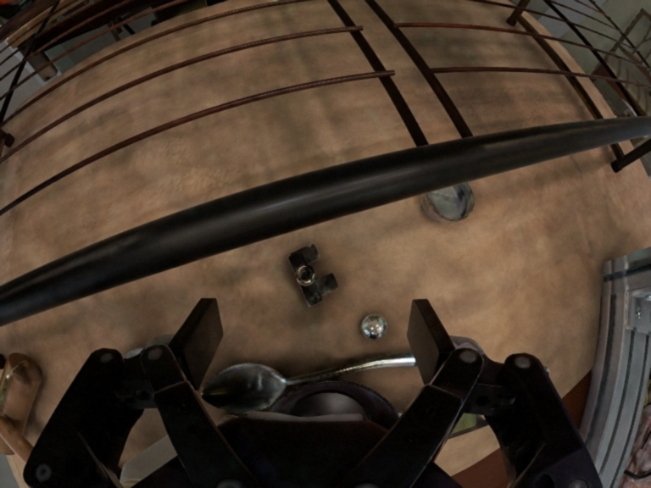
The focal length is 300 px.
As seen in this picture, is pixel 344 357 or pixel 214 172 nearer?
pixel 344 357

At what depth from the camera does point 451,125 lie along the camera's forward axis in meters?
0.26

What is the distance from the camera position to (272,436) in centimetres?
6.2

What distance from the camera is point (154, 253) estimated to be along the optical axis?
67mm

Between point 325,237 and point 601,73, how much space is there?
1873mm

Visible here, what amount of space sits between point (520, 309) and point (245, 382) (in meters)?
0.23

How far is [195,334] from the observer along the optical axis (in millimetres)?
102

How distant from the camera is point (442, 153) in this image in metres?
0.08

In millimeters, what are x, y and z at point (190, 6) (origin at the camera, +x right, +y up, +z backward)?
(-238, 419, -374)

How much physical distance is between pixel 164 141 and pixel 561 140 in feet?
0.95

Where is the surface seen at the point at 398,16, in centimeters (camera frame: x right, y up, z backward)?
(9.6, 29.9, -30.8)

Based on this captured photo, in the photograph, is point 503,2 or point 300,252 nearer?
point 300,252

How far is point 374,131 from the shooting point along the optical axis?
25.1 cm

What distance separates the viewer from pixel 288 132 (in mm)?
246

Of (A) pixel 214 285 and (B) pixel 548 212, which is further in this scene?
(B) pixel 548 212

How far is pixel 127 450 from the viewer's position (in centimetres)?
16.7

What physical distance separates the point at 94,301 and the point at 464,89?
41.9cm
